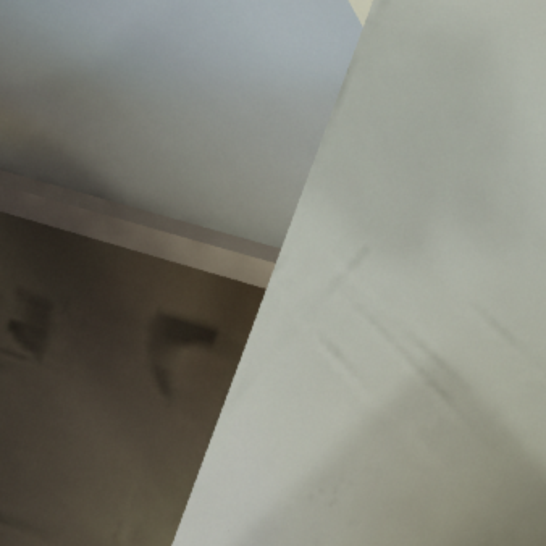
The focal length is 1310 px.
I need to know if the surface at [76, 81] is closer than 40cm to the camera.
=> No.
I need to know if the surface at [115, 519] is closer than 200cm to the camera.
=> Yes.
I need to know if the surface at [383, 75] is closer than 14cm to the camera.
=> No.
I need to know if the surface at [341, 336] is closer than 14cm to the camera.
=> No.
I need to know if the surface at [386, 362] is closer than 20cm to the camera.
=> No.
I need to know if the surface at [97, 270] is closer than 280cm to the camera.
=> Yes.
